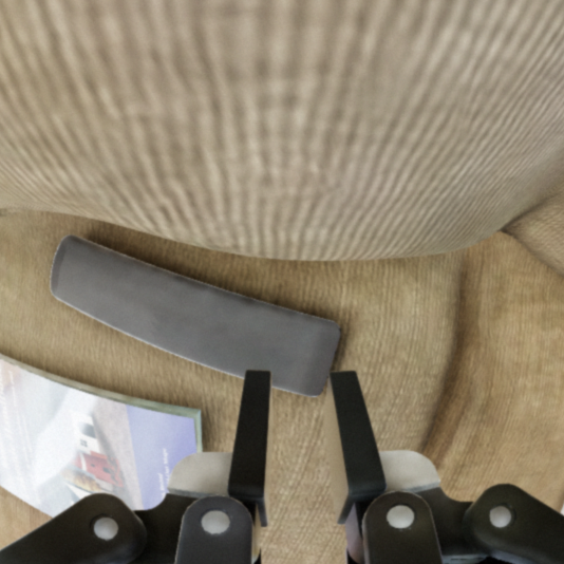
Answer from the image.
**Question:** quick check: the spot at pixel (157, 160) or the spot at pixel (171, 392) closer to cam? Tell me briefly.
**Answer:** Pretty sure it's the spot at pixel (157, 160).

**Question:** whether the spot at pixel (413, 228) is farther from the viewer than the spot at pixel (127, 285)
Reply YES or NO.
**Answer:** NO.

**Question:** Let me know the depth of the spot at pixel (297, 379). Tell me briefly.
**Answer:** Estimated at 16.1 cm.

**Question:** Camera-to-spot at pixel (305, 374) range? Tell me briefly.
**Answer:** Its depth is about 16.0 cm.

